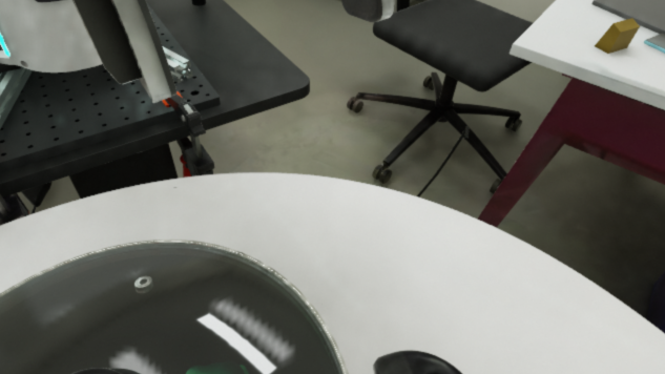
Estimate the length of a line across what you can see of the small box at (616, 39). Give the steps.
True size: about 7.9 cm
Opposite edges: (606, 52), (633, 19)
Size in pixels = sqrt((633 - 606)^2 + (52 - 19)^2) = 43 px
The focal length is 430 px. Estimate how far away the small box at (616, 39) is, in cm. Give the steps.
Distance = focal length * true size / size in pixels = 430 * 7.9 / 43 = 79.0 cm
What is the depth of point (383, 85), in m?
2.040
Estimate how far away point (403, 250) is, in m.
0.435
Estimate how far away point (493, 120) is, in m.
1.888
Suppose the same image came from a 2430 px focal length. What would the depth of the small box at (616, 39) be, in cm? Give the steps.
Distance = focal length * true size / size in pixels = 2430 * 7.9 / 43 = 446.4 cm
